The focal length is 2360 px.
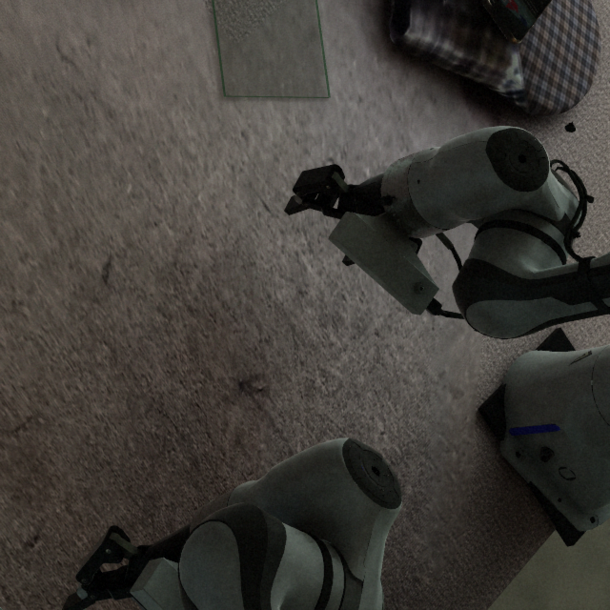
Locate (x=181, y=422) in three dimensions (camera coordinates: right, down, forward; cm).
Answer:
(-13.1, 12.5, 250.9)

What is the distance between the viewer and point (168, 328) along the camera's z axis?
8.276ft

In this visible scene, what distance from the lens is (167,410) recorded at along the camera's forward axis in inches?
98.46

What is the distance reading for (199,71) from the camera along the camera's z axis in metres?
2.62

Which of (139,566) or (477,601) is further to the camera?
(477,601)

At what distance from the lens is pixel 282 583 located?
71.95 inches

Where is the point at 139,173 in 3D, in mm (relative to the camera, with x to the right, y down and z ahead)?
(-178, -141, 2542)

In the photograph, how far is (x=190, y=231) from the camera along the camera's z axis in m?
2.57

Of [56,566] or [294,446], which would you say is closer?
[56,566]

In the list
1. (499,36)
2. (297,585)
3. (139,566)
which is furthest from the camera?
(499,36)

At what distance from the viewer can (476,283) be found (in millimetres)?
2382

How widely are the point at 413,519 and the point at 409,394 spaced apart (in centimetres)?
14.5

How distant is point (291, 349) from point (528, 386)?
313 mm

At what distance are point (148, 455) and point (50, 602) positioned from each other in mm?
197

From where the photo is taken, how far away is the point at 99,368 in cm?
246.1

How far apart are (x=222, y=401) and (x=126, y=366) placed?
0.409 ft

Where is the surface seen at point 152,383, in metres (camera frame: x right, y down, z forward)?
(-0.161, 0.083, 2.496)

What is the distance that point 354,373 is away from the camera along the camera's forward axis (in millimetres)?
2659

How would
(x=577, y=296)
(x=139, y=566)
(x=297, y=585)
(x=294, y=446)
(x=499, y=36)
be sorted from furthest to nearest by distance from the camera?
(x=499, y=36) > (x=294, y=446) > (x=577, y=296) > (x=139, y=566) > (x=297, y=585)

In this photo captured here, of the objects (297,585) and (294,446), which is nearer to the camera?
(297,585)

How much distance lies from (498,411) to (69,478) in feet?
1.93

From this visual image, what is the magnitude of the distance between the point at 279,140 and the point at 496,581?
22.31 inches

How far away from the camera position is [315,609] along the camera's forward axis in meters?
1.86
